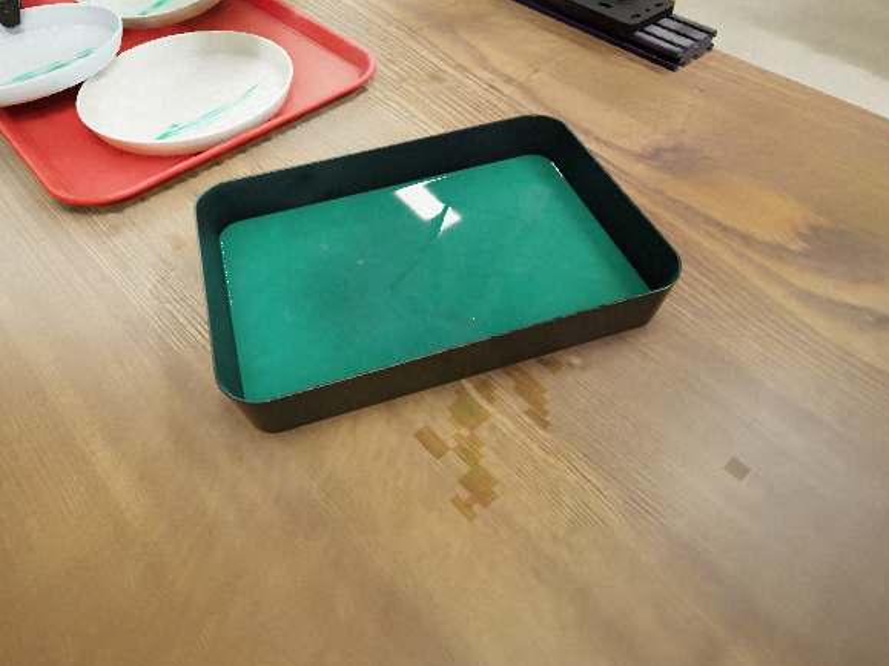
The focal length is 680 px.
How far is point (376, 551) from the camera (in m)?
0.325
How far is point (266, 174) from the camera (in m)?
0.468
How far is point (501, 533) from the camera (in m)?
0.329
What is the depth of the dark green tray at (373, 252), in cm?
42.2
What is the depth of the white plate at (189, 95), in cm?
57.3
